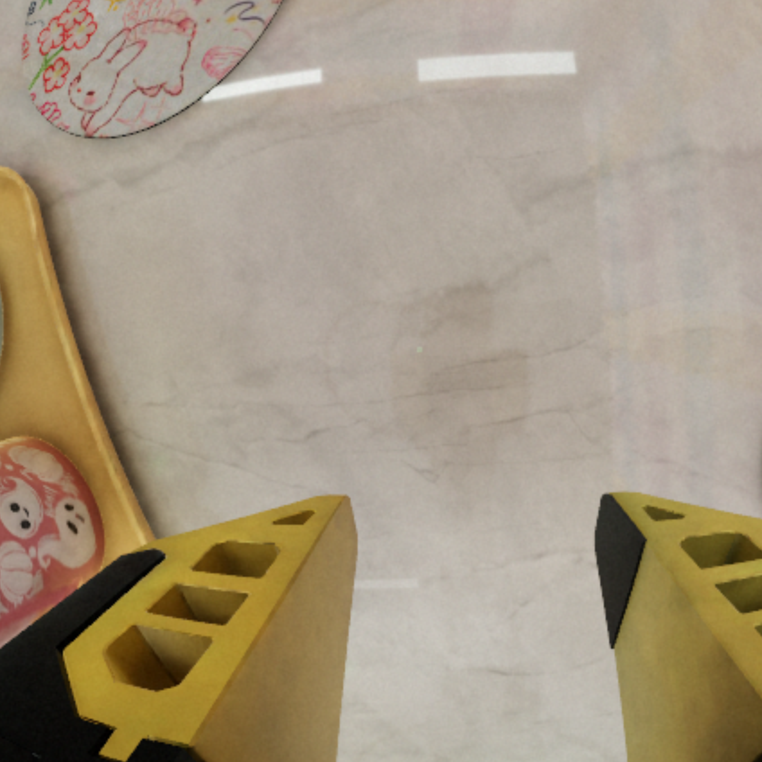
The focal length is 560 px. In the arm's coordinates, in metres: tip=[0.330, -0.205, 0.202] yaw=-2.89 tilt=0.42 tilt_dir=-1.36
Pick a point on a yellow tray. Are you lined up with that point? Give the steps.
Yellow tray: at (40, 399)
Going straight down, the gripper lands at: (464, 397)
Gap right in the image ≈ -0.211 m
Gap up in the image ≈ -0.002 m
Image right, in the arm's axes = (cos(yaw), sin(yaw)) = (cos(-2.89), sin(-2.89)) = (-0.969, -0.249)
Image up, in the arm's axes = (-sin(yaw), cos(yaw)) = (0.249, -0.969)
Move = gap right · image right + gap up · image up = -0.211 · (-0.969, -0.249) + (-0.002) · (0.249, -0.969) = (0.204, 0.054) m
Target = tip + move = (0.330, -0.205) + (0.204, 0.054) = (0.534, -0.151) m
Distance to move = √(0.204² + 0.054²) = 0.211 m
Lined up (within 0.02 m)? 0.211 ≥ 0.02, so no
